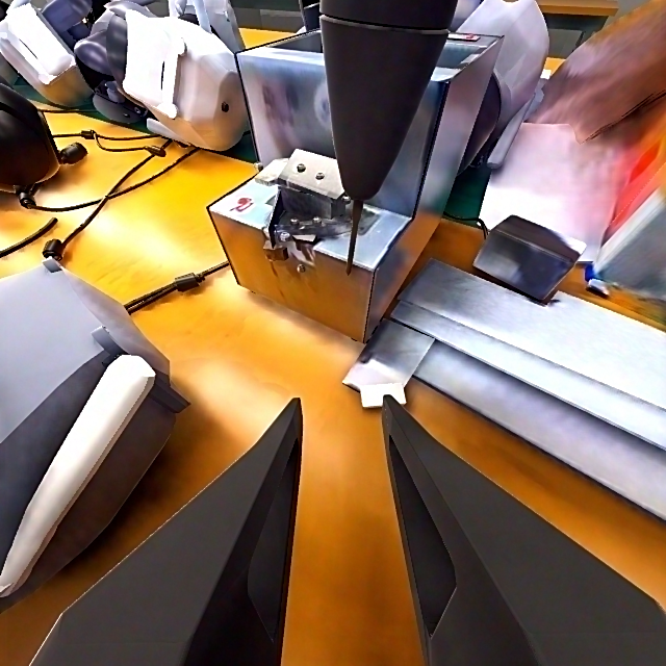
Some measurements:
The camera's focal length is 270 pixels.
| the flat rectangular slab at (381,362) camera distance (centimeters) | 18.9 |
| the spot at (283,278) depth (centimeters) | 19.0 |
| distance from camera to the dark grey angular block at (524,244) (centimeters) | 21.2 |
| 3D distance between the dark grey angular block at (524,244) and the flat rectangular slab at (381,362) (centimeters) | 15.1 |
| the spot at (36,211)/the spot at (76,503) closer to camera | spot at (76,503) |
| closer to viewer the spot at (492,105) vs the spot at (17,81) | spot at (492,105) |
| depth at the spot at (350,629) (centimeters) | 12.1 |
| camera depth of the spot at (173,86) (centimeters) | 30.5 |
